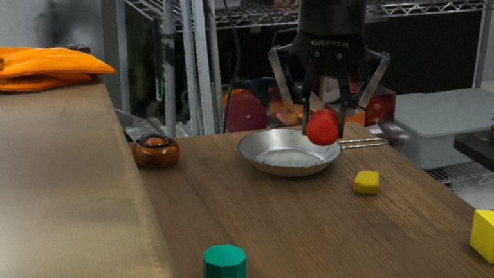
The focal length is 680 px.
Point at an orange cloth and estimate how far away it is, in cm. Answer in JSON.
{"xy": [53, 71], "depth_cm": 76.0}
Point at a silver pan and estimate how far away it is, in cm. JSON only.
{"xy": [275, 156], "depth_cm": 92.7}
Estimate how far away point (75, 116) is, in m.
0.681
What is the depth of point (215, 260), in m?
0.598
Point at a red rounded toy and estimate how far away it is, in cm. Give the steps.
Pixel: (320, 135)
Endpoints: (321, 146), (323, 109)
Size in pixels = √((323 - 321)² + (146 - 109)²) = 37 px
Physical size ≈ 4.3 cm
Depth = focal length × physical size / size in pixels = 680 × 4.3 / 37 = 79.0 cm
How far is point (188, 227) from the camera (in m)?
0.739
